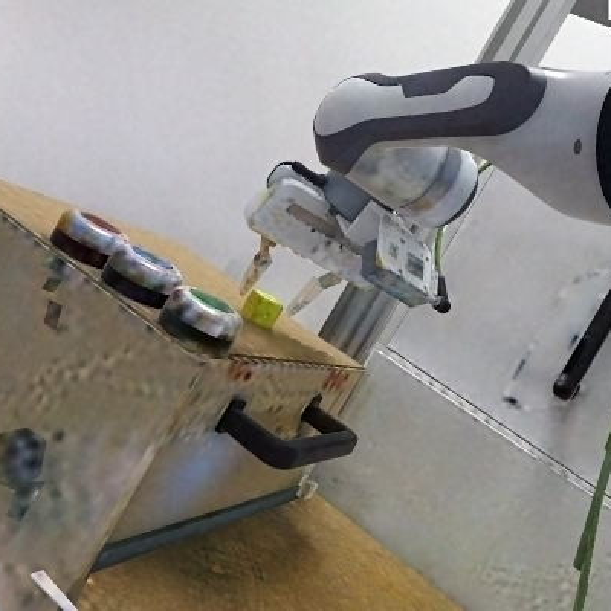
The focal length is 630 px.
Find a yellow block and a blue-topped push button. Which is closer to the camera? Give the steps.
Yellow block: pixel (257, 307), depth ≈ 78.2 cm
Blue-topped push button: pixel (139, 272), depth ≈ 58.1 cm
Depths: 58.1 < 78.2
Closer: blue-topped push button
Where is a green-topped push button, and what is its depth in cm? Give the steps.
Position in the image: (202, 333)
Opposite edges: (165, 302), (236, 338)
Apparent span = √((236 - 165)² + (338 - 302)²) = 80 px
Real span ≈ 7.0 cm
Depth = focal length · real span / apparent span = 630 · 7.0 / 80 = 55.1 cm
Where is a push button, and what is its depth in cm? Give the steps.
Position in the image: (87, 246)
Opposite edges: (80, 260), (97, 226)
Apparent span = √((97 - 80)² + (260 - 226)²) = 38 px
Real span ≈ 3.8 cm
Depth = focal length · real span / apparent span = 630 · 3.8 / 38 = 63.0 cm
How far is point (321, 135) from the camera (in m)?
0.586
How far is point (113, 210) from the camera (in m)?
1.688
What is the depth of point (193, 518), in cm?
69.6
